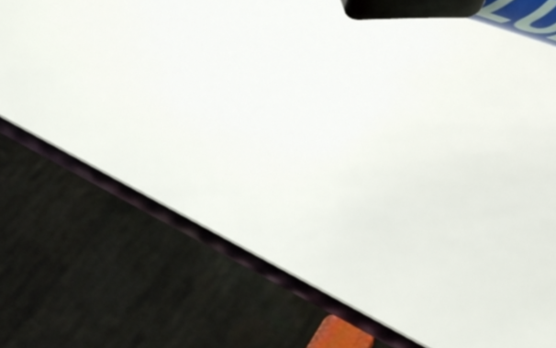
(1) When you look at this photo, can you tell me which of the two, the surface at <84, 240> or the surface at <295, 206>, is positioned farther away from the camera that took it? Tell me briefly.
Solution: The surface at <84, 240>.
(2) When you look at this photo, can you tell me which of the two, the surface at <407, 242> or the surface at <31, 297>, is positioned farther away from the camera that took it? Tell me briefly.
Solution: The surface at <31, 297>.
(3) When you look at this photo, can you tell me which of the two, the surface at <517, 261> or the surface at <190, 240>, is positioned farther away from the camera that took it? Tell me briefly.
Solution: The surface at <190, 240>.
